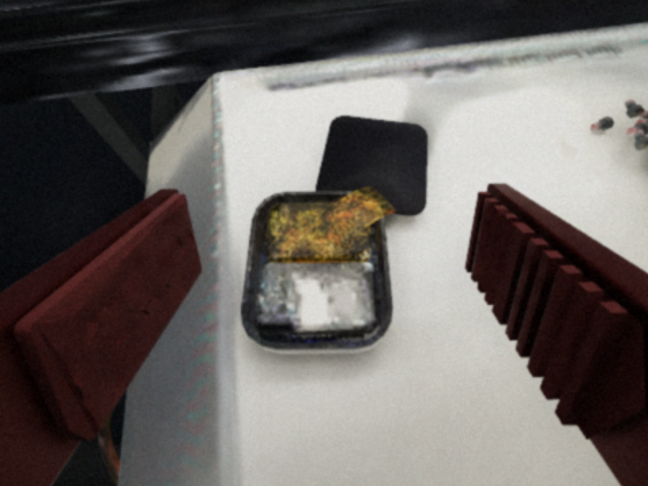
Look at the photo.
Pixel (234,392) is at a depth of 0.088 meters.
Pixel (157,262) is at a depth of 0.065 meters.
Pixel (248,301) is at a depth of 0.088 meters.
